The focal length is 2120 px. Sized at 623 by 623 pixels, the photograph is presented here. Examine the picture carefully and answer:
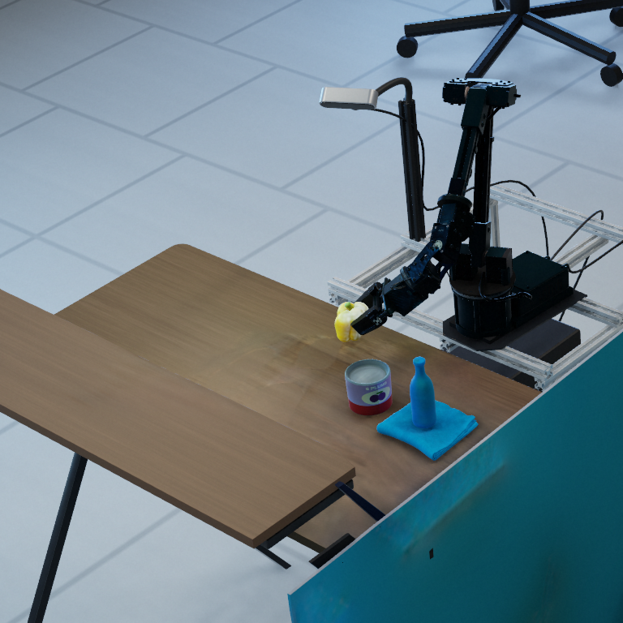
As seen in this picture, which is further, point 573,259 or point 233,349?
point 573,259

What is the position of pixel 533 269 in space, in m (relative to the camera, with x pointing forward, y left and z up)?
(3.331, -0.348, 0.066)

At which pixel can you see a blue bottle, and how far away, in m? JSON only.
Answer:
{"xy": [423, 395], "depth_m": 2.970}

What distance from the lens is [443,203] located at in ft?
10.095

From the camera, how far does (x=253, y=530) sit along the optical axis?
104.45 inches

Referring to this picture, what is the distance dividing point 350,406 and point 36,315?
487 mm

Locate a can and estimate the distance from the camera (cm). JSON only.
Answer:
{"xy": [363, 387], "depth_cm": 303.9}

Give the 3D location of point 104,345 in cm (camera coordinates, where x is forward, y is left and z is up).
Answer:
(305.8, 29.8, -4.8)

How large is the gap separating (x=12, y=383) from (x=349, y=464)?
53.8 centimetres

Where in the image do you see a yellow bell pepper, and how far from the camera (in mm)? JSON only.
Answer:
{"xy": [348, 316], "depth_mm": 3096}

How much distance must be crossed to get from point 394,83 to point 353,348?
1.478 ft

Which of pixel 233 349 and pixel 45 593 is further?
pixel 45 593

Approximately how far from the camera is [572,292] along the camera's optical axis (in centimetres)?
335.0

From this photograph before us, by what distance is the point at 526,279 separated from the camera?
130.24 inches

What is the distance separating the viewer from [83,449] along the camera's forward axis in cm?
284.3

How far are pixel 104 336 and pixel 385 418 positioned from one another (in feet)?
1.705

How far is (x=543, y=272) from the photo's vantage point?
10.900 ft

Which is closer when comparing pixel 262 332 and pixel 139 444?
pixel 139 444

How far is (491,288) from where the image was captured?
10.594ft

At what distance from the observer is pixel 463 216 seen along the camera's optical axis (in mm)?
3069

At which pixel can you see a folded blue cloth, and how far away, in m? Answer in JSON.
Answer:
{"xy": [443, 435], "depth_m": 2.992}
